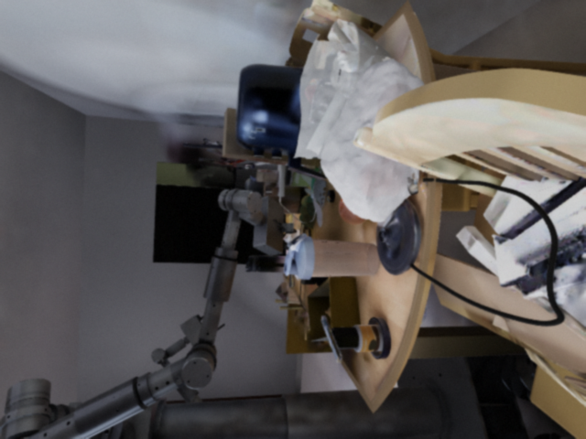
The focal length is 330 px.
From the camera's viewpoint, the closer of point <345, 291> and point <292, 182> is point <345, 291>.
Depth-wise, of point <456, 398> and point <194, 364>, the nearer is point <194, 364>.
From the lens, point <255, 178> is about 54.6 in away.
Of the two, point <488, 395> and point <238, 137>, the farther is point <488, 395>.
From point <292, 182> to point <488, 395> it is 39.6 in.
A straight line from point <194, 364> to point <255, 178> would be 34.5 in long.
